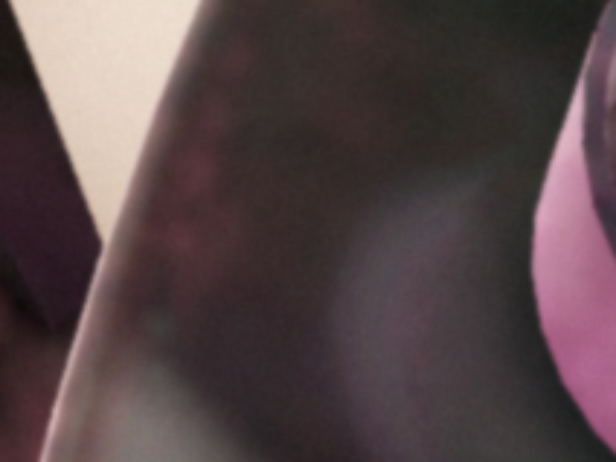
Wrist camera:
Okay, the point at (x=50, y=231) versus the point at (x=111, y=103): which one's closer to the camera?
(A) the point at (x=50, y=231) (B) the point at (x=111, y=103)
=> (A)
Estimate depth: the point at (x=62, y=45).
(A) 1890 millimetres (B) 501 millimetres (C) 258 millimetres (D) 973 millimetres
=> (D)
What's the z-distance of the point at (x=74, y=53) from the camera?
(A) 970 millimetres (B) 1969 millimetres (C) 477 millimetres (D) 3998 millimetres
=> (A)
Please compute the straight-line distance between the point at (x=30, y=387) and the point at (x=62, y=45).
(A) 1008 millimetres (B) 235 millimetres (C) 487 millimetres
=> (B)
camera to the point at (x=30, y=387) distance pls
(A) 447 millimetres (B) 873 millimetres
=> (B)
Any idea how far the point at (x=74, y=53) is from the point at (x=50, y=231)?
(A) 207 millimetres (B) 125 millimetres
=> (A)
